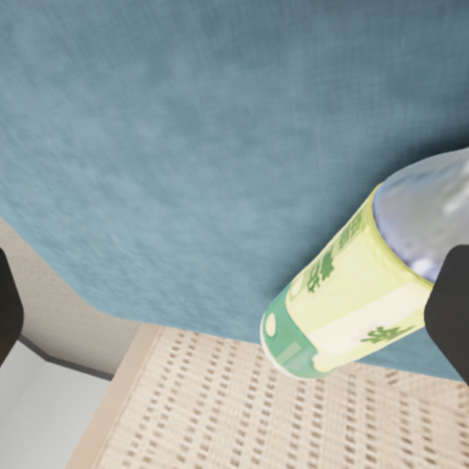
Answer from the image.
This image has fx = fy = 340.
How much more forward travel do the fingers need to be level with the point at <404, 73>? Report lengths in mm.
94mm.
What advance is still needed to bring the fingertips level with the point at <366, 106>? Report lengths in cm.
10.2cm.
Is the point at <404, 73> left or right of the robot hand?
Right.
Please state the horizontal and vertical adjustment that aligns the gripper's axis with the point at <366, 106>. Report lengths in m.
0.071m to the right; 0.018m up.
